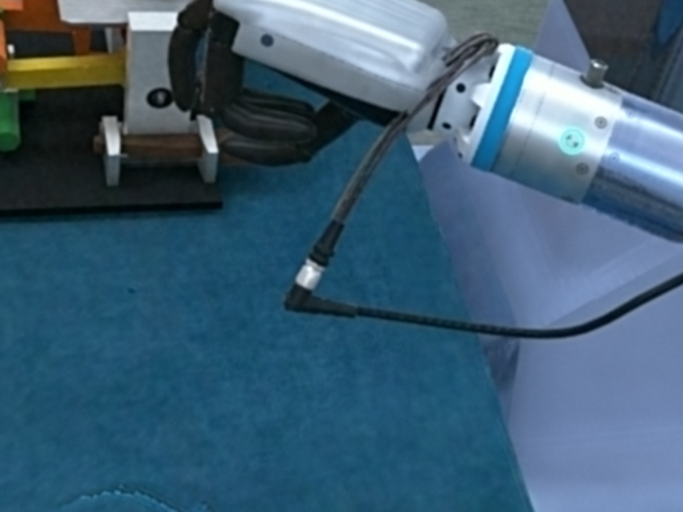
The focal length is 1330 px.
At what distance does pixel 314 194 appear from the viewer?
93.3 centimetres

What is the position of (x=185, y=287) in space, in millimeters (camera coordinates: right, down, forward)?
(-99, 20, 858)

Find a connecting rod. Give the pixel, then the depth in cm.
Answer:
(65, 68), 87.2 cm

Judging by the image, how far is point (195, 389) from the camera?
80.5 centimetres

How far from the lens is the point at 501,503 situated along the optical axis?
0.78m

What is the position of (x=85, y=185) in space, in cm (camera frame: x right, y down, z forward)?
(-16.6, -4.5, 89.1)

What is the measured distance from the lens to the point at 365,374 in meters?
0.83

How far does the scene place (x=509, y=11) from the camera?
2.31m

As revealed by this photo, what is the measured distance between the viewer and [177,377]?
0.81 m

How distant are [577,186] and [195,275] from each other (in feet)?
1.15

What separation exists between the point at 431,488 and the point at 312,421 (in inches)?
3.28

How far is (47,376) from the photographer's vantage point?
2.612 feet

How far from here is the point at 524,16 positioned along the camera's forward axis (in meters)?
2.31
